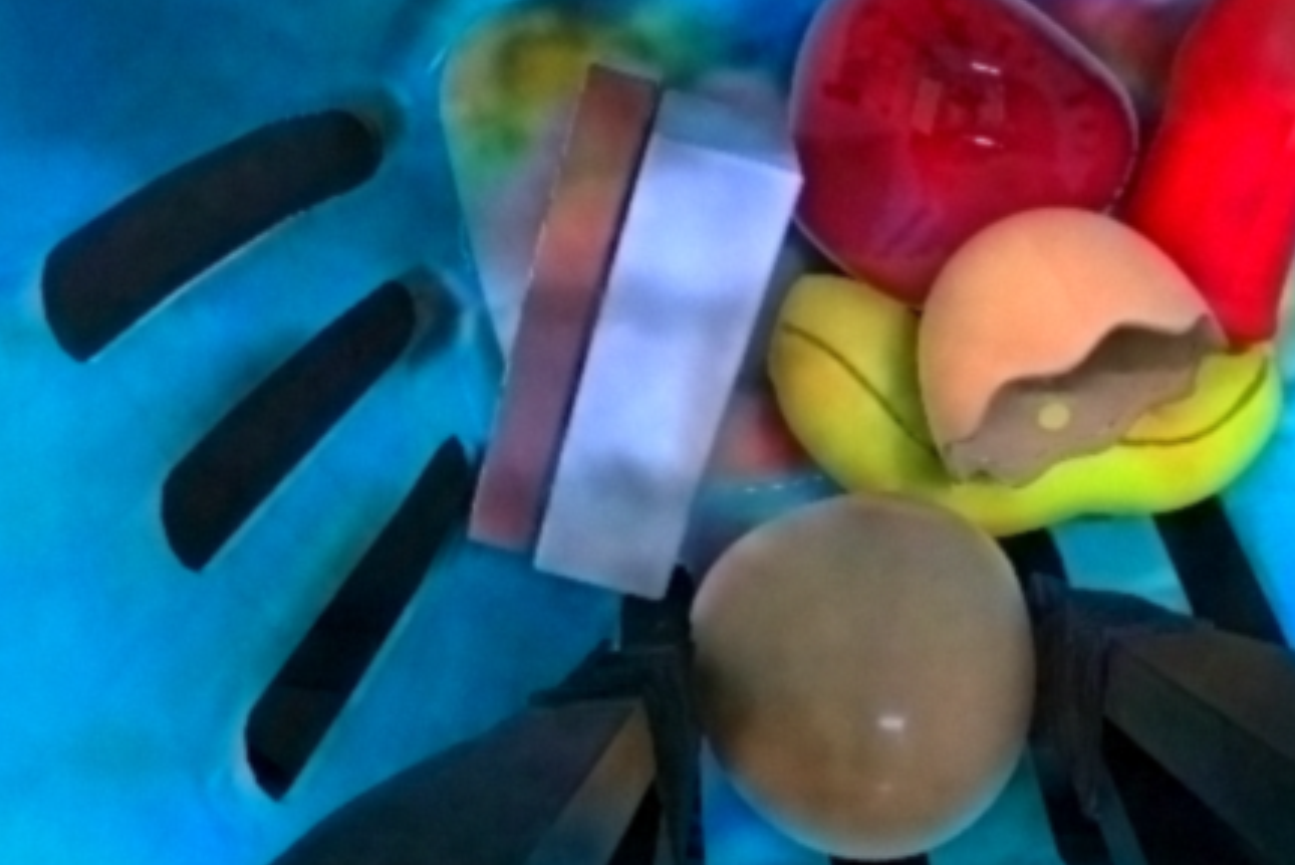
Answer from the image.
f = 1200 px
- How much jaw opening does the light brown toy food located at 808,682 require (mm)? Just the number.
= 39
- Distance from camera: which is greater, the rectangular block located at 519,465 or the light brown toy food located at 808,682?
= rectangular block
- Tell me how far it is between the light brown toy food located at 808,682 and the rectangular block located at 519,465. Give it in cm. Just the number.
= 7.4
